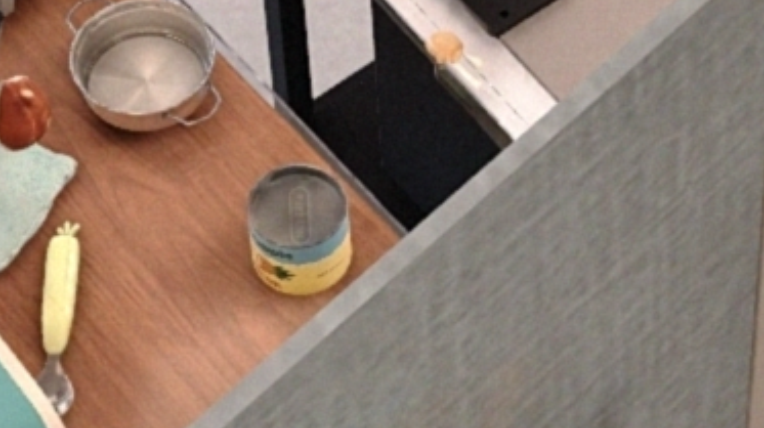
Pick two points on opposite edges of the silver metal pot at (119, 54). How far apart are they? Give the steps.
Actual span: about 9.8 cm
Edges: (70, 65), (214, 59)
Span in the image = sqrt((214 - 70)^2 + (65 - 59)^2) = 144 px
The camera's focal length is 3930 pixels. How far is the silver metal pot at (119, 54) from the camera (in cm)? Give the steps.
Depth = focal length * actual span / span in the image = 3930 * 9.8 / 144 = 267.5 cm
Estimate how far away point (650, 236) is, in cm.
260.4
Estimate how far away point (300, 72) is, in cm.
326.6
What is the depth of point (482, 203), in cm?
237.9
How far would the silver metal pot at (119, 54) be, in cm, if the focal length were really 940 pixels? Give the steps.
Depth = focal length * actual span / span in the image = 940 * 9.8 / 144 = 64.0 cm
